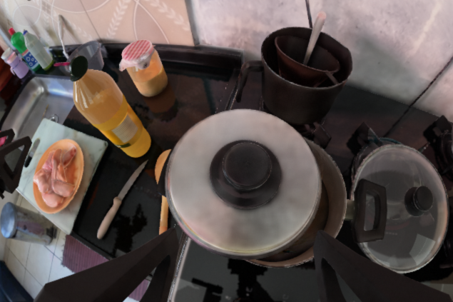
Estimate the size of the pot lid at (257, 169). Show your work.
Real span ≈ 16.4 cm
Edge pixels: (189, 238), (297, 130)
Span in the image = √((297 - 189)² + (238 - 130)²) = 153 px
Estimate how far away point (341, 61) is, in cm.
34.8
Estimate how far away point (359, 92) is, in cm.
50.3
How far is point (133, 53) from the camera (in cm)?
42.0
